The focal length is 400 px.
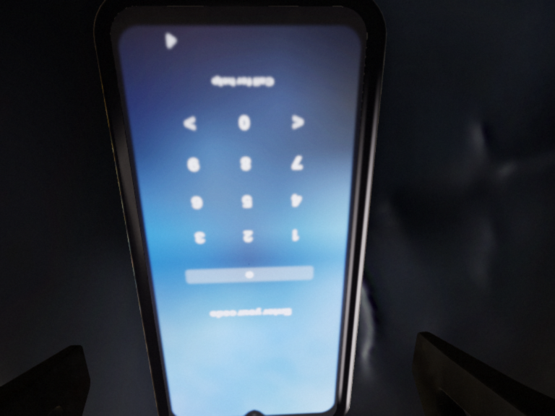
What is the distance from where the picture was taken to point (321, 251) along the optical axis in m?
0.140

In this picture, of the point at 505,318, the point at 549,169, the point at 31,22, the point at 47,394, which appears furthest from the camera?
the point at 505,318

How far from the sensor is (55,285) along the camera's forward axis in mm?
151

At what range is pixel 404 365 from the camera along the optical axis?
0.583ft

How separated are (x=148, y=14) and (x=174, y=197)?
5.3 cm

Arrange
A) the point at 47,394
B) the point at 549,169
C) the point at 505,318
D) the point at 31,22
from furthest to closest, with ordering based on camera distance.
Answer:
the point at 505,318
the point at 549,169
the point at 31,22
the point at 47,394

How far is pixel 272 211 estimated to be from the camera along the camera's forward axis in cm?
13.3

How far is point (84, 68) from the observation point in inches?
4.76

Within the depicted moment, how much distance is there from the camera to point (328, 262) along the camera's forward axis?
0.142 m

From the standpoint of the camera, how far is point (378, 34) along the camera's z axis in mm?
112

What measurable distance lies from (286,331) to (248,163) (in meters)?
0.068

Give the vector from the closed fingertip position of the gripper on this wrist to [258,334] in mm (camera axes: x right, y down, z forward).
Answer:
(-1, 8, 42)

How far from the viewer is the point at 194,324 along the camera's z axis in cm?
14.9

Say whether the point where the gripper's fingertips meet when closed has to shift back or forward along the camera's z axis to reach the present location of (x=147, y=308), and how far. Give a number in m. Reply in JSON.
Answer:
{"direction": "forward", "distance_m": 0.034}

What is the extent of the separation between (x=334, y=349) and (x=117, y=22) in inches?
5.27

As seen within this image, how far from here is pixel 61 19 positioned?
4.54 inches

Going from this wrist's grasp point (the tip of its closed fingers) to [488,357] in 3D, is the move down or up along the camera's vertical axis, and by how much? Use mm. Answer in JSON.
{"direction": "down", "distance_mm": 27}

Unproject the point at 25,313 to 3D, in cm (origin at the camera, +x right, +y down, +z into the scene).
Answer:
(-9.7, 4.1, 15.5)

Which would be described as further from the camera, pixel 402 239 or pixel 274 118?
pixel 402 239

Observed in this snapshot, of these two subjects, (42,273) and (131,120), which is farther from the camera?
(42,273)

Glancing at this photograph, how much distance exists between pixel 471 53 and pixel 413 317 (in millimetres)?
103

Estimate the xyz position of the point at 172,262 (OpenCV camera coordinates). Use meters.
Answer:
(-0.036, 0.019, 0.138)

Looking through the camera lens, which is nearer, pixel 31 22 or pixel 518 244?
pixel 31 22

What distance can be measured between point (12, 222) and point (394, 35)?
0.141 metres

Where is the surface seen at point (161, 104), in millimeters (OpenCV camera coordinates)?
(-34, -30, 117)

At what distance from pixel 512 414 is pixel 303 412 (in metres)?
0.116

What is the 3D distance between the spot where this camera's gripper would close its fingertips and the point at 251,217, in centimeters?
4.4
